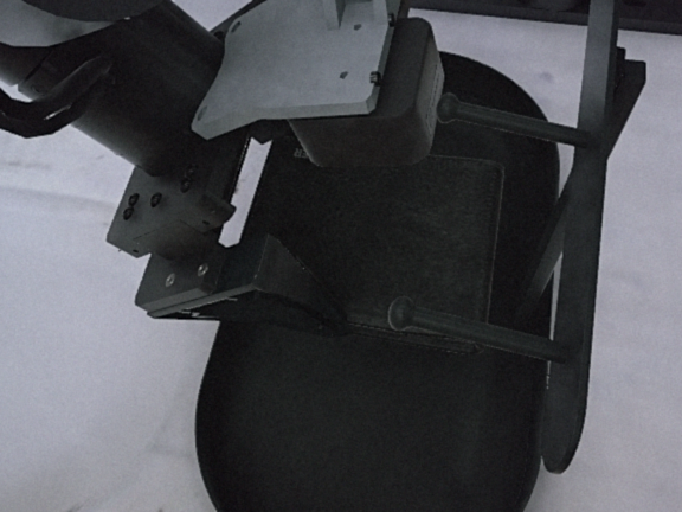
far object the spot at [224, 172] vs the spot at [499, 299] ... The spot at [499, 299].
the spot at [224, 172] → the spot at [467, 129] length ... 22.7 cm.
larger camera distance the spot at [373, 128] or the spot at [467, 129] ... The spot at [467, 129].
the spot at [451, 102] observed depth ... 19.4 cm.
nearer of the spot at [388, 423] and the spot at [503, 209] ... The spot at [388, 423].
